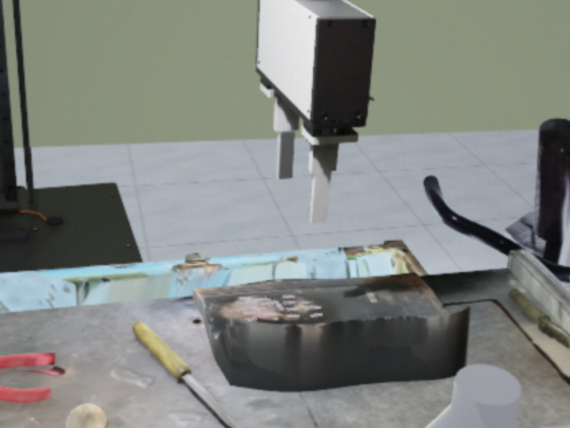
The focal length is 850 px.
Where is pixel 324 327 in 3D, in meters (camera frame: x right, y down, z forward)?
(0.030, 0.086, 0.650)

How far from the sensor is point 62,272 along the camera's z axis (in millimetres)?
866

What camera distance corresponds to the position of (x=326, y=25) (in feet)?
1.933

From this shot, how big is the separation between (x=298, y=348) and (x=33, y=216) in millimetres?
992

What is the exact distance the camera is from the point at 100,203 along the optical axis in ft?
5.222

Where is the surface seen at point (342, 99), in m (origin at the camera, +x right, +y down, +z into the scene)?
(0.042, -0.084, 0.618)

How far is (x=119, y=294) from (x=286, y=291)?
19.4cm

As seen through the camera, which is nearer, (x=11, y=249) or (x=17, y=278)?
(x=17, y=278)

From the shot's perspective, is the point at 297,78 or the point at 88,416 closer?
the point at 88,416

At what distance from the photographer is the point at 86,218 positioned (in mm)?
1534

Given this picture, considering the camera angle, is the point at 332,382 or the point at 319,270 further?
the point at 319,270

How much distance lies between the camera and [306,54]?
617mm

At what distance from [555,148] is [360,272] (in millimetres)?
561

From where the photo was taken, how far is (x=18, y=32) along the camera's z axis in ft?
4.643

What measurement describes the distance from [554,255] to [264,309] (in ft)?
2.930

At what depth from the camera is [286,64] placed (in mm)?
666

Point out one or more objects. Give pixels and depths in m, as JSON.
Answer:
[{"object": "yellow tool handle", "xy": [156, 345], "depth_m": 0.691}, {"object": "large black block", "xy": [403, 338], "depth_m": 0.668}]

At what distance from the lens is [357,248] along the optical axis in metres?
0.940
